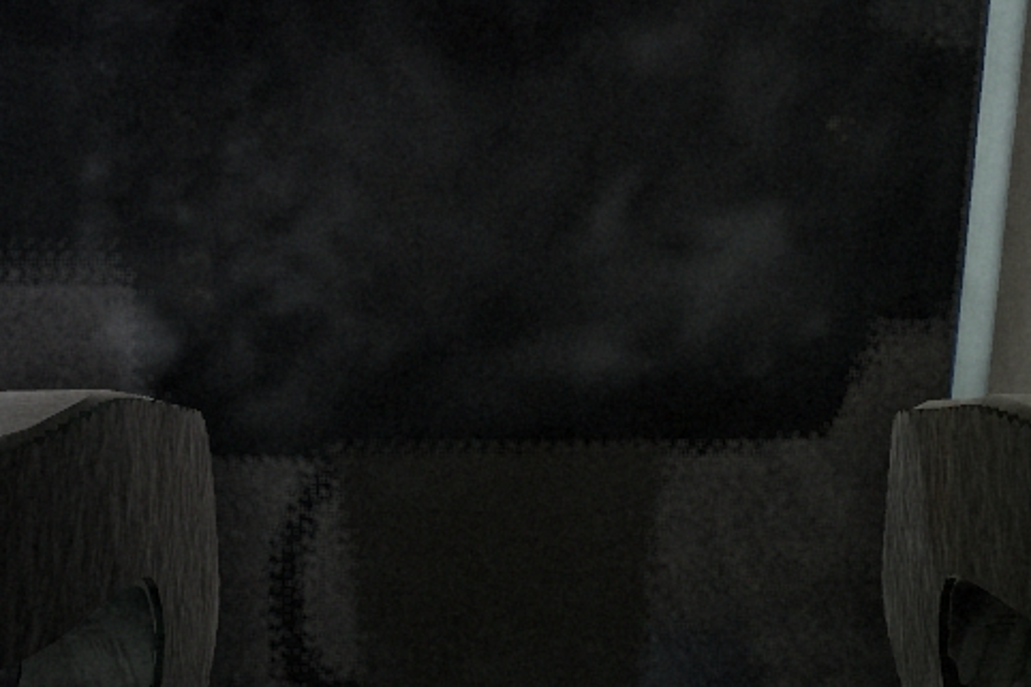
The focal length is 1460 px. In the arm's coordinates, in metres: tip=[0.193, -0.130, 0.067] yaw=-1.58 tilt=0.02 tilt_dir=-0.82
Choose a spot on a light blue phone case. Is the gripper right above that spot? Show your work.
Light blue phone case: at (1008, 22)
Spot straight below the gripper: (534, 414)
Gap right in the picture ≈ 0.030 m
Gap up in the picture ≈ 0.026 m
Picture right, in the arm's axes = (cos(yaw), sin(yaw)) = (cos(-1.58), sin(-1.58)) = (-0.009, -1.000)
Picture up, in the arm's axes = (-sin(yaw), cos(yaw)) = (1.000, -0.009)
Move = gap right * picture right + gap up * picture up = 0.030 * (-0.009, -1.000) + 0.026 * (1.000, -0.009) = (0.026, -0.030) m
Target = tip + move = (0.193, -0.130) + (0.026, -0.030) = (0.219, -0.160) m
Distance to move = sqrt(0.026^2 + (-0.030)^2) = 0.040 m
Lined up (within 0.02 m)? 0.040 >= 0.02, so no
